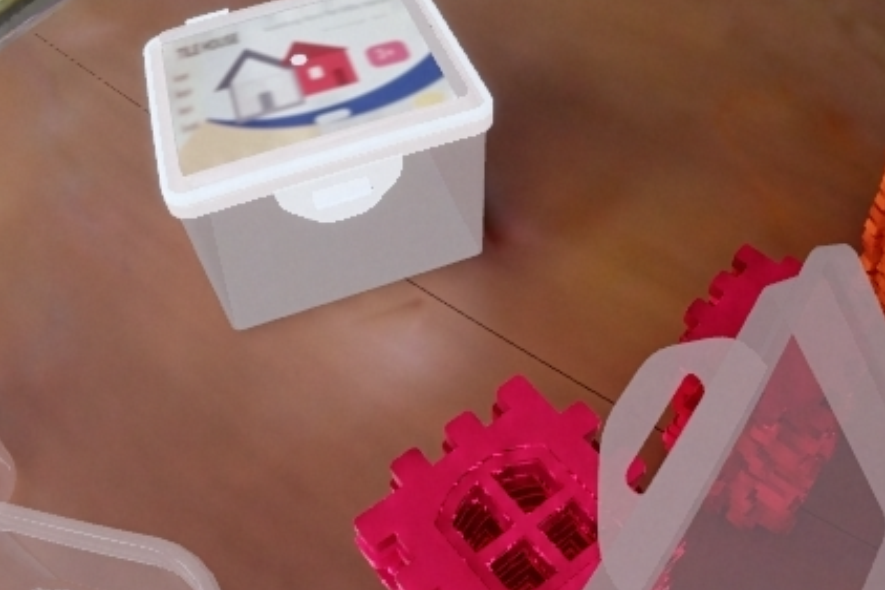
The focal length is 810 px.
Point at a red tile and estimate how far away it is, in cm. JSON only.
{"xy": [435, 561], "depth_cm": 14.5}
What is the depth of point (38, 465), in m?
0.274
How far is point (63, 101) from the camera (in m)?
0.412
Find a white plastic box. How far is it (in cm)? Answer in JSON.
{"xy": [305, 181], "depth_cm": 27.1}
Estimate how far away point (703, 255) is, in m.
0.360
